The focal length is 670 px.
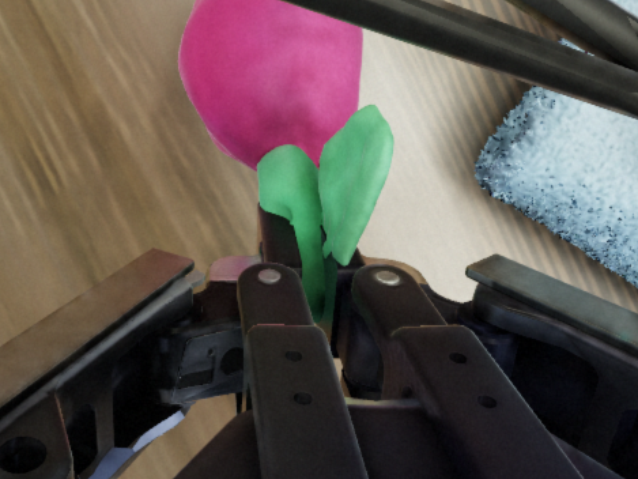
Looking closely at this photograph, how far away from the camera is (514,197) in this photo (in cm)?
21.0

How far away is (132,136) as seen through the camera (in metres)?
0.196

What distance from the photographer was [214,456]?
8.9 centimetres

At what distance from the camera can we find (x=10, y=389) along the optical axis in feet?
0.276

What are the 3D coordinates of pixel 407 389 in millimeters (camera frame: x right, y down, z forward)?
(12, 22, 108)

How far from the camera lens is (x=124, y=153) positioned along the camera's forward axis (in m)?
0.196

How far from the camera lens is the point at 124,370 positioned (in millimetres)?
119

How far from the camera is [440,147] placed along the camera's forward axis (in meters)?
0.224

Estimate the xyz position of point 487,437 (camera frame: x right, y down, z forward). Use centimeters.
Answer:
(2.0, 2.4, 8.9)

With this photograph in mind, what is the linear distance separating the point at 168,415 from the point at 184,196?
9.4cm

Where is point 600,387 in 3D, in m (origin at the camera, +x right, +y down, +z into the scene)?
(0.043, 0.023, 0.118)

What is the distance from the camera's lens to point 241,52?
14.8 cm

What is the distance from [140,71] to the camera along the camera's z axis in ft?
0.638
